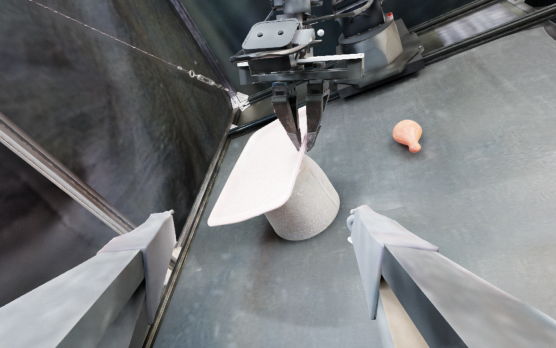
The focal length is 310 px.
How far am I from point (450,222), measured at the fingertips? In centimeters, please. Just the number.

36.3

left or right to line up w/ point (332,265)?

right

To center the gripper on point (516,215), go left or right?

right

Measured only along the gripper's pointing direction, how far away from the fingertips is point (332,265)? In centimeters, please. Just the number.

19.0

